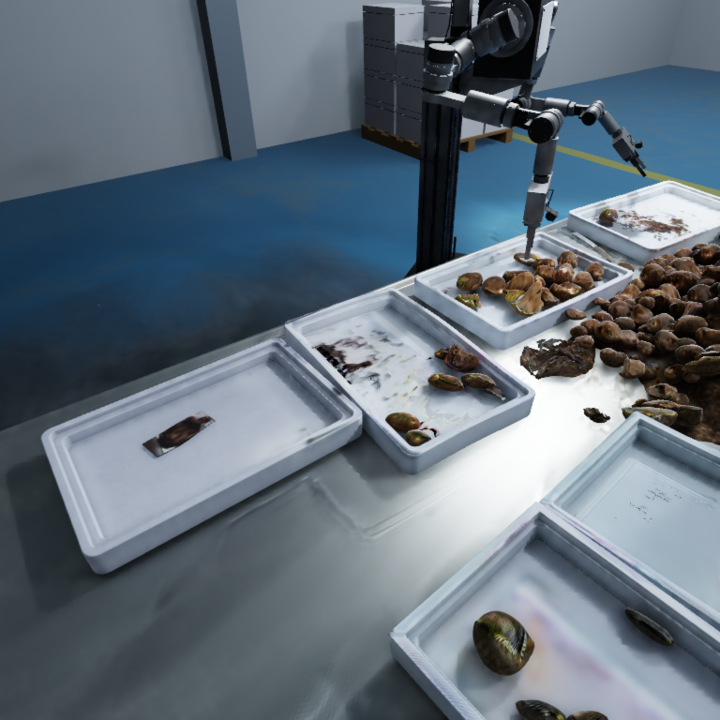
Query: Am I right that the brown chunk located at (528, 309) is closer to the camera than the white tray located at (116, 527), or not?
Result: No.
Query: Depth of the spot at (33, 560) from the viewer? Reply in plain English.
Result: Measured from the camera, the spot at (33, 560) is 79.0 centimetres away.
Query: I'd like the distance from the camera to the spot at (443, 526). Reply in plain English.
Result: The camera is separated from the spot at (443, 526) by 82.0 centimetres.
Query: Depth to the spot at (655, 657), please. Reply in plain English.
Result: The camera is separated from the spot at (655, 657) by 64.5 centimetres.
